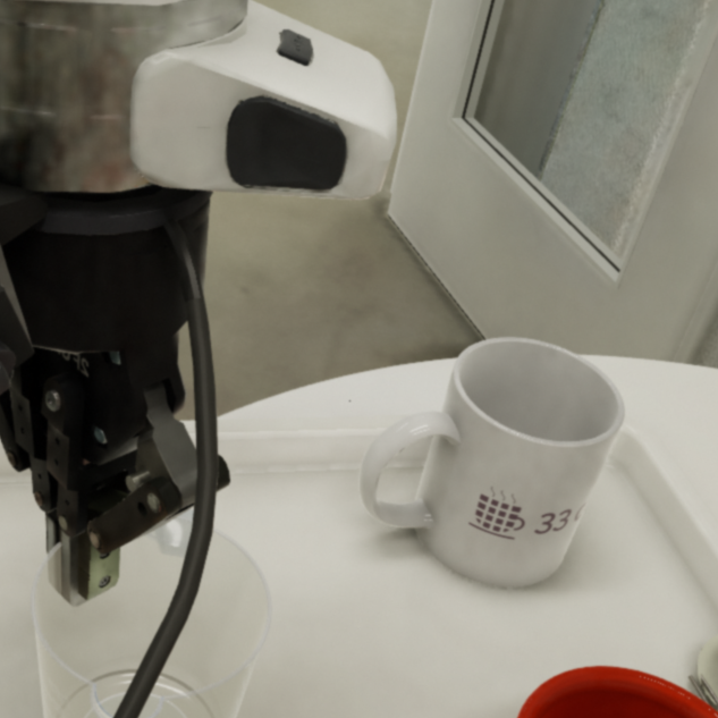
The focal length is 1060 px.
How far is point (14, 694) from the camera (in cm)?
44.2
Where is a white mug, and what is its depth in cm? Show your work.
Position in the image: (558, 437)
Edges: (439, 561), (536, 340)
Span in pixels = sqrt((536 - 439)^2 + (561 - 340)^2) = 241 px
Physical span ≈ 12.0 cm
Distance from the camera = focal length * physical span / span in pixels = 1060 * 12.0 / 241 = 52.8 cm
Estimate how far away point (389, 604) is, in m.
0.507
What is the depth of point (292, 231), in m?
2.249
